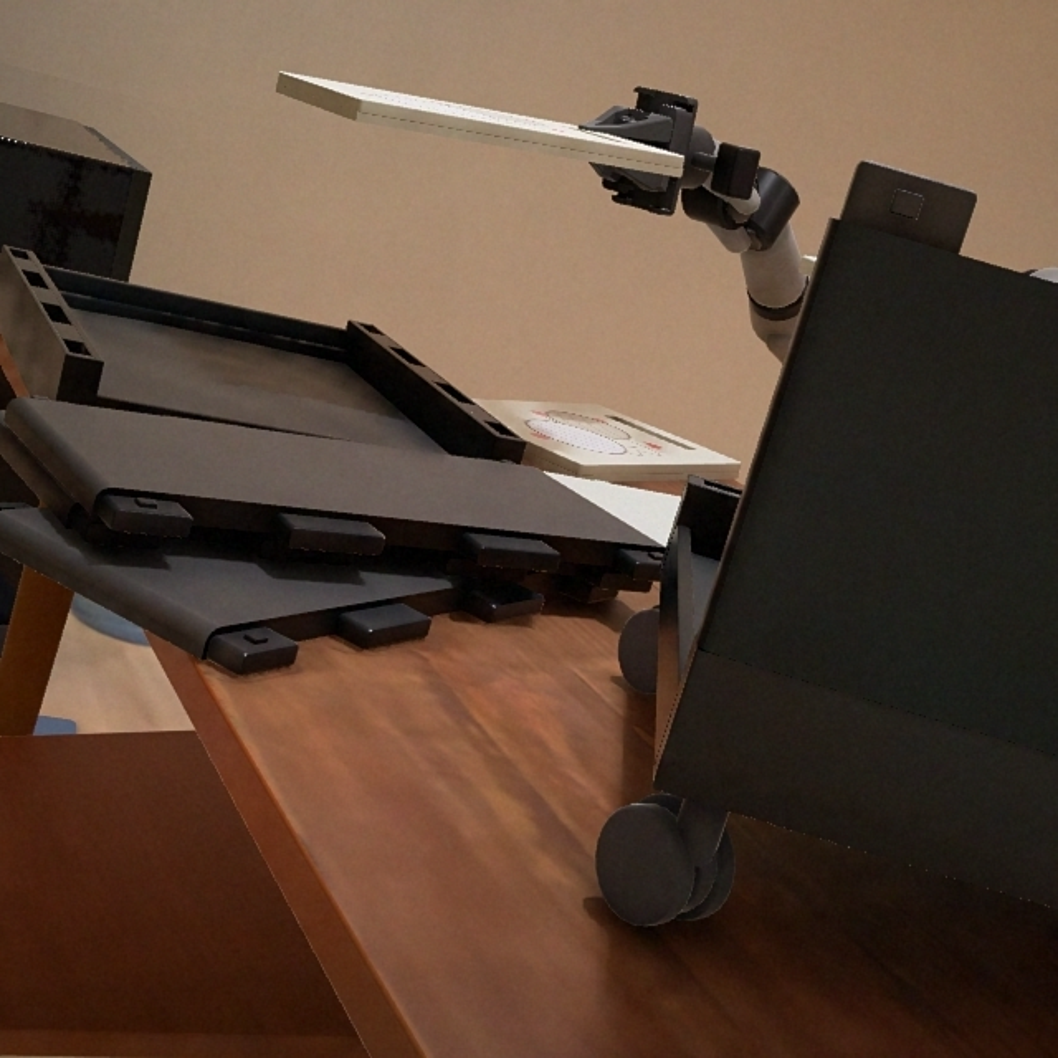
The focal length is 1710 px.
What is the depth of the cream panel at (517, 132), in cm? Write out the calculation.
True size ≈ 31.8 cm
Edges: (276, 88), (682, 163)
Size in pixels = √((682 - 276)² + (163 - 88)²) = 413 px
Distance from the camera = focal length · true size / size in pixels = 1710 · 31.8 / 413 = 131.7 cm
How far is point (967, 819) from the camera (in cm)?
61.1
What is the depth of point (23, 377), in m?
1.204
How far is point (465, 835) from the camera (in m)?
0.691
